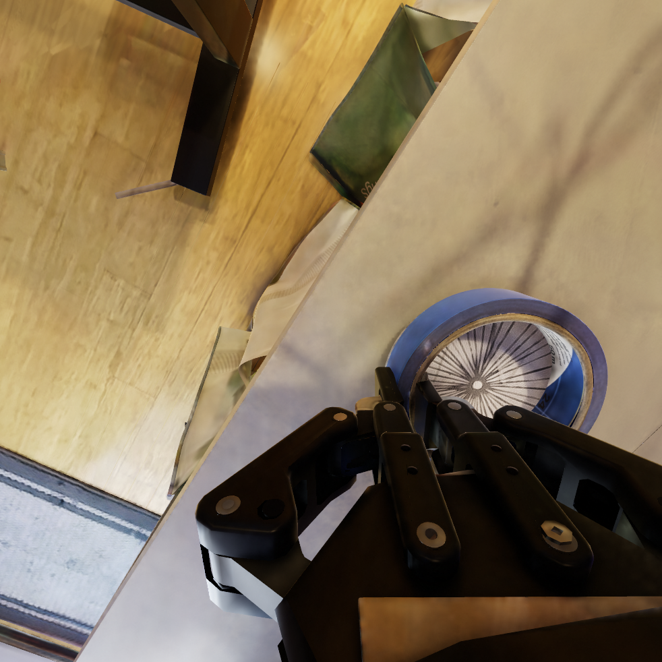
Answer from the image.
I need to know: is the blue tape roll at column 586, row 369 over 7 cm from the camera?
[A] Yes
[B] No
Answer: A
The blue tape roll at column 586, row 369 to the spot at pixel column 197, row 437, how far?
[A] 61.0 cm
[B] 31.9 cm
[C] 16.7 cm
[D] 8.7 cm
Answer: A
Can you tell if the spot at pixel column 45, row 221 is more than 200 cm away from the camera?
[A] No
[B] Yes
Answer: A
